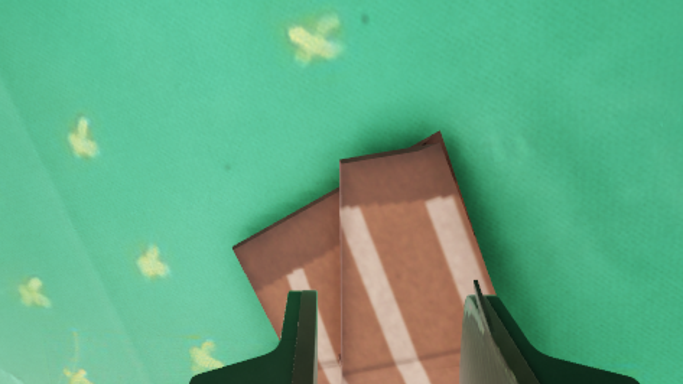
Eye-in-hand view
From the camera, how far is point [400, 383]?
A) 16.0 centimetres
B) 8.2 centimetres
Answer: A) 16.0 centimetres
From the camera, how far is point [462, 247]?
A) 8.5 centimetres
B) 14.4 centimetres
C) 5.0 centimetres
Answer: B) 14.4 centimetres
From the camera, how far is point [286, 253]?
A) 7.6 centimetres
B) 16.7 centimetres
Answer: B) 16.7 centimetres
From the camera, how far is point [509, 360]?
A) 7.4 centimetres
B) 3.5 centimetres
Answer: A) 7.4 centimetres
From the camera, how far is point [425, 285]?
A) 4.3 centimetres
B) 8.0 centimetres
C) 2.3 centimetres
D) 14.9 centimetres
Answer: D) 14.9 centimetres
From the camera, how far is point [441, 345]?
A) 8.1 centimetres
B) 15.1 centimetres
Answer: B) 15.1 centimetres
